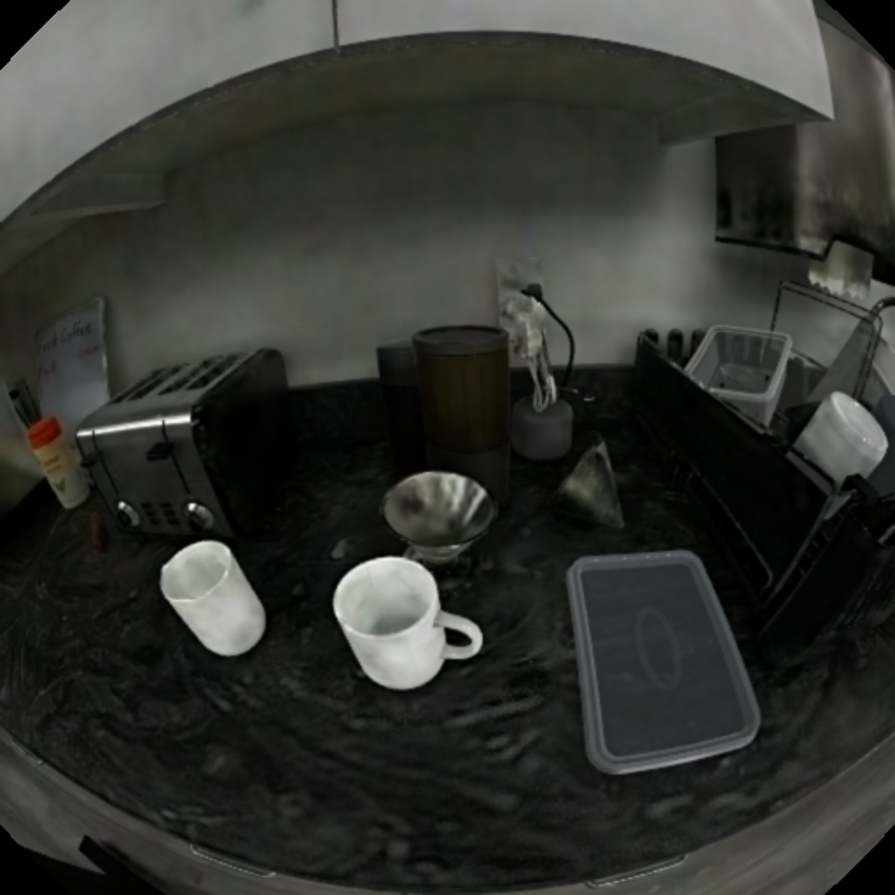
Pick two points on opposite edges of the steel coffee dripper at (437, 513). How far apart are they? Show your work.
Physical span ~ 11.9 cm
Edge pixels: (405, 478), (482, 562)
Span in the image = sqrt((482 - 405)**2 + (562 - 478)**2) = 114 px
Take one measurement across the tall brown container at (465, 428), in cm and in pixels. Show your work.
Physical span ~ 9.6 cm
Edge pixels: (423, 430), (510, 427)
Span in the image = sqrt((510 - 423)**2 + (430 - 427)**2) = 87 px
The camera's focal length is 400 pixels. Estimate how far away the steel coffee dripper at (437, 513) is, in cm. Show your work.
Distance = focal length * physical span / span in the image = 400 * 11.9 / 114 = 41.8 cm
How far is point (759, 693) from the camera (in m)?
0.226
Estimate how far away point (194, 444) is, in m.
0.373
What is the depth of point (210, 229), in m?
0.483
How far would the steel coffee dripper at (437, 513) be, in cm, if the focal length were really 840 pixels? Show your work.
Distance = focal length * physical span / span in the image = 840 * 11.9 / 114 = 87.7 cm
